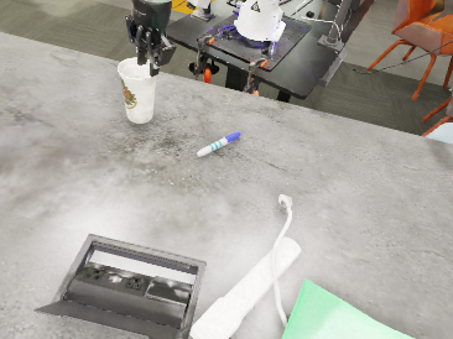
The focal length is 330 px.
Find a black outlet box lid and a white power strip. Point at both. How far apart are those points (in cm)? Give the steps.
Black outlet box lid: pixel (69, 309), depth ≈ 49.4 cm
White power strip: pixel (235, 308), depth ≈ 54.0 cm
Gap across the image ≈ 24.7 cm
Depth gap = 54.0 - 49.4 = 4.6 cm
Straight-line distance = sqrt(gap across the image^2 + depth gap^2) = sqrt(24.7^2 + 4.6^2) = 25.1 cm
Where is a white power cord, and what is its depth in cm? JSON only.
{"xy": [282, 198], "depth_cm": 70.7}
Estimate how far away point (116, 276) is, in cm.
60.3
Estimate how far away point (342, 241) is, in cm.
70.2
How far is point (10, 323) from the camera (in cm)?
50.7
